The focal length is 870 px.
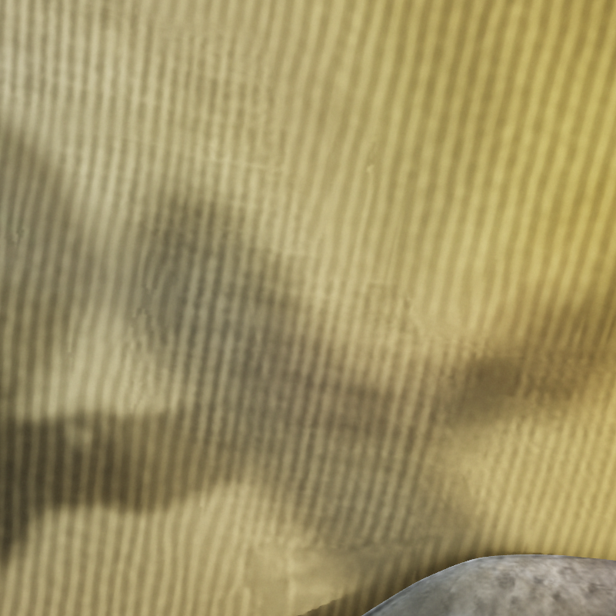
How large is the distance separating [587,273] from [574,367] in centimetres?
3.7

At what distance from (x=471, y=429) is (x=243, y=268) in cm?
10.9

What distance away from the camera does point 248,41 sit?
305 mm

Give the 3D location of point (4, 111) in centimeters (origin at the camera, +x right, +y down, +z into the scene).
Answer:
(-11.0, -7.1, 31.7)

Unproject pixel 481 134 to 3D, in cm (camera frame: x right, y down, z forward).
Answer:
(6.2, -6.2, 30.9)

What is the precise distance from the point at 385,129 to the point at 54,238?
129mm

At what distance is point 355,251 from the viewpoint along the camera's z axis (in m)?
0.33

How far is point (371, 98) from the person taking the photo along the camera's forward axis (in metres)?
0.31

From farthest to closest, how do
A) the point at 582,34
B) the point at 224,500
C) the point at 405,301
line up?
1. the point at 224,500
2. the point at 405,301
3. the point at 582,34

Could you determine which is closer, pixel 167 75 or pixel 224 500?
pixel 167 75

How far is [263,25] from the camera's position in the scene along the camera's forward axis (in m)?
0.30

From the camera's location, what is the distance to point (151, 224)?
1.067 ft

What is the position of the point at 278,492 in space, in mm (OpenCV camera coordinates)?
(-12, 74, 354)

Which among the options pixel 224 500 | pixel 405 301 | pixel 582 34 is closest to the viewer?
pixel 582 34

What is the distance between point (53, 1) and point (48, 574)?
0.23 meters

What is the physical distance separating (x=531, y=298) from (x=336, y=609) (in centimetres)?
15.3

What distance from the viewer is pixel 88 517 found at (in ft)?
1.17

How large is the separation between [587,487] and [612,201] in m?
0.12

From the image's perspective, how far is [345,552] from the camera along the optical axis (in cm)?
36.1

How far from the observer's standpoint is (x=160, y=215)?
32.4 centimetres

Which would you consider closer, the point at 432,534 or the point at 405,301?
the point at 405,301

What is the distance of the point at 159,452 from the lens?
348 mm

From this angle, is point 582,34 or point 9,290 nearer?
point 582,34
